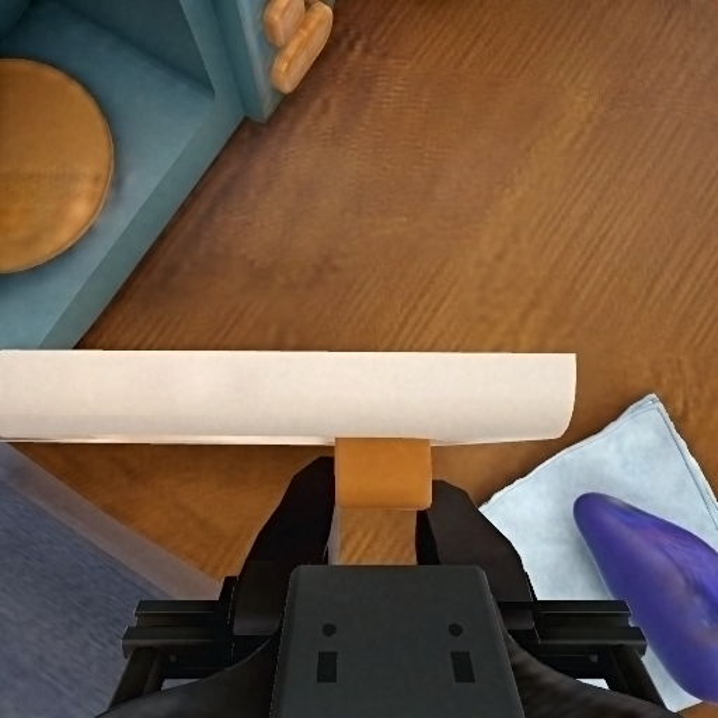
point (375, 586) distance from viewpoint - 8 centimetres
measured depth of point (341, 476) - 11 centimetres
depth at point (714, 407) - 24 centimetres
